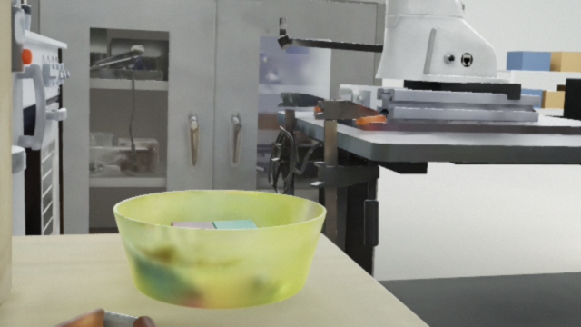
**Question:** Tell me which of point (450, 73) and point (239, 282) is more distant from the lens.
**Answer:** Point (450, 73), I'd say.

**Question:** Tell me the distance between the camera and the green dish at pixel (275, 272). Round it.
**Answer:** Close to 0.4 m.

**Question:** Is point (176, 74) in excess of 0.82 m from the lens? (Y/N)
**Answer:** Y

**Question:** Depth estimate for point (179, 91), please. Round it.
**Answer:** Estimated at 1.9 m.

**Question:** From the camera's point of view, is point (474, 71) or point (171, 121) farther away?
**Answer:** point (171, 121)

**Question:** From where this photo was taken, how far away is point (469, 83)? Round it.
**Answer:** The depth is 1.2 m.

